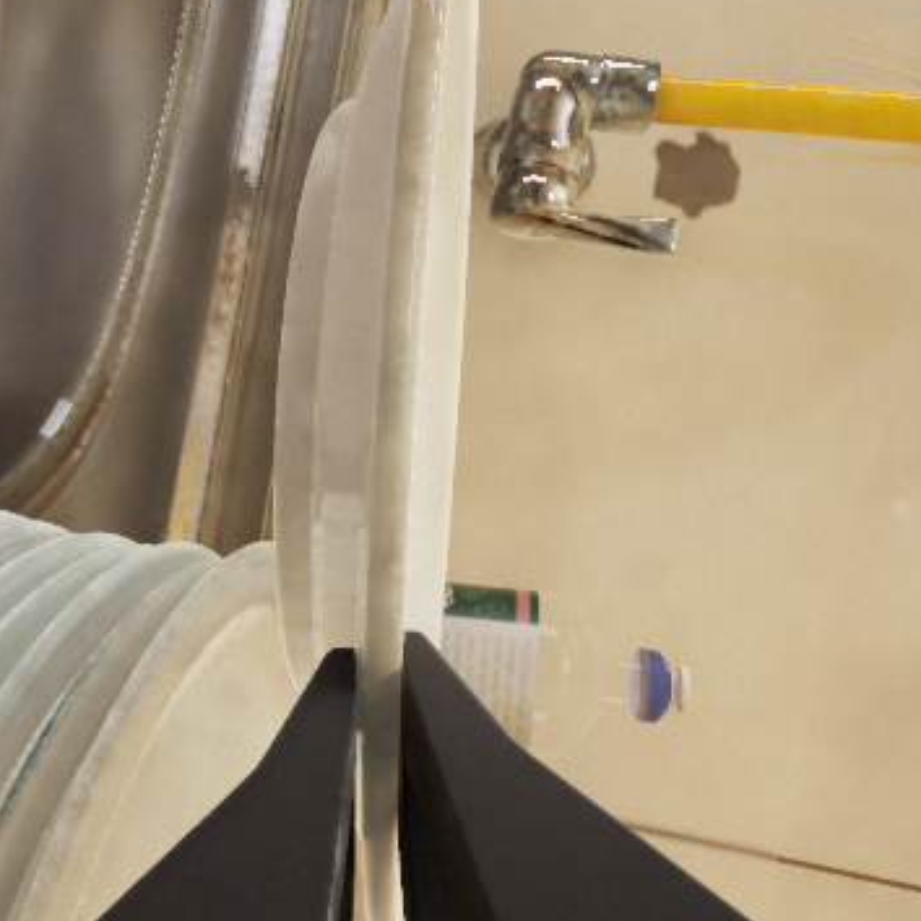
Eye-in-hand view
Query: Is the tap near (545, 126) positioned less than 50 cm from the arm's fingertips? True or false?
Result: True.
Query: whats the distance gripper tips -> the tap lever
Tell me briefly.
Result: Something like 31.1 cm.
